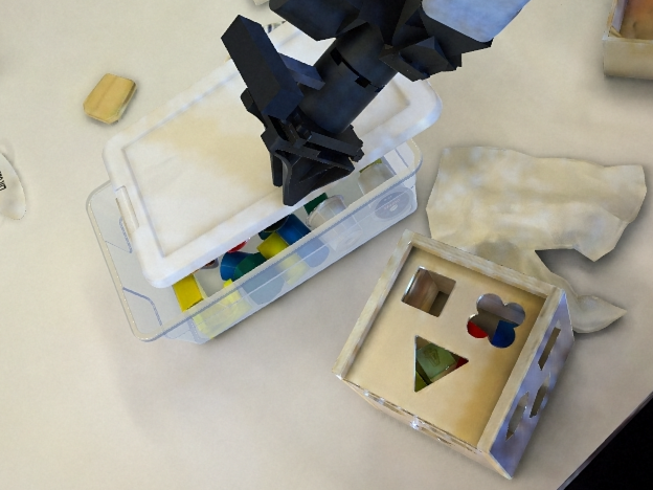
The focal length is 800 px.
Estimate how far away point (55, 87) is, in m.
1.170
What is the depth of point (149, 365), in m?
0.909
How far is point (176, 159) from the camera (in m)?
0.856
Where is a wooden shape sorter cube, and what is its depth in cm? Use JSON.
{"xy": [480, 409], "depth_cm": 62.2}
